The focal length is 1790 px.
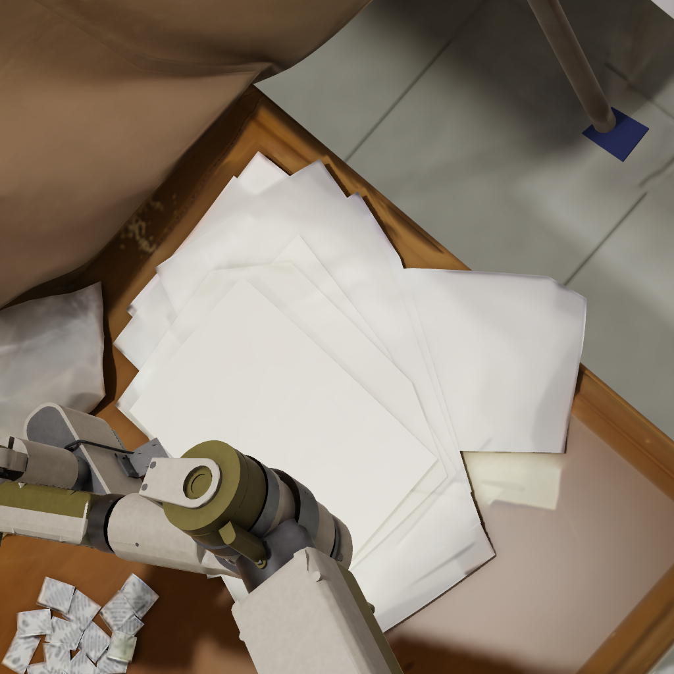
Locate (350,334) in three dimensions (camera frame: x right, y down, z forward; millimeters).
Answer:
(13, -3, 1769)

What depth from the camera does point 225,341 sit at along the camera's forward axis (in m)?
1.809

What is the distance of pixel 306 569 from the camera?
1.157 m

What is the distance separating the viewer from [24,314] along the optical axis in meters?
1.834

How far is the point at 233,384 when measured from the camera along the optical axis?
179.4 centimetres

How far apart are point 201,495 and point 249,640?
0.335 ft

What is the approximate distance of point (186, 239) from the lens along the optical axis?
1.873 m

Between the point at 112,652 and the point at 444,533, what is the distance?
36.0 cm

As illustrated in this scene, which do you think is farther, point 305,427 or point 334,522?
point 305,427

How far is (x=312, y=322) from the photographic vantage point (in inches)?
70.30

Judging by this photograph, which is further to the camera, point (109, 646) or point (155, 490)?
point (109, 646)

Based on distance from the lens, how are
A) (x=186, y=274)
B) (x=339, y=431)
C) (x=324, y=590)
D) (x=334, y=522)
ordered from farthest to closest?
(x=186, y=274), (x=339, y=431), (x=334, y=522), (x=324, y=590)

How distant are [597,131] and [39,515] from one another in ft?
4.443

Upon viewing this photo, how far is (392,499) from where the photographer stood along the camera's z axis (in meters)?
1.707

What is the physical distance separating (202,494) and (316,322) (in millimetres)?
611

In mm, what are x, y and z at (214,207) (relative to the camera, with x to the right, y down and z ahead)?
(-128, -136, 1872)

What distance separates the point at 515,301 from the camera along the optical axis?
1.734 m
